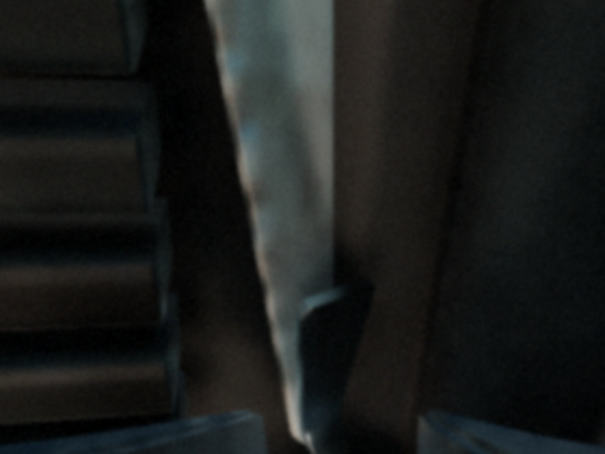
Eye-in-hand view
Which one is deeper in the image, the spot at pixel (400, 314) or the spot at pixel (31, 238)?
Answer:
Between the spot at pixel (31, 238) and the spot at pixel (400, 314), the object deeper in the scene is the spot at pixel (400, 314).
What's the distance from my viewpoint to the spot at pixel (281, 269)?
Answer:
Along the camera's viewing axis, the spot at pixel (281, 269) is 3.2in out.
I'm checking: the spot at pixel (106, 219) further than 2in from the camera?
Answer:
Yes.
What's the z-distance of the spot at pixel (20, 394) from the camera?
Answer:
The spot at pixel (20, 394) appears at a camera distance of 3.2in.
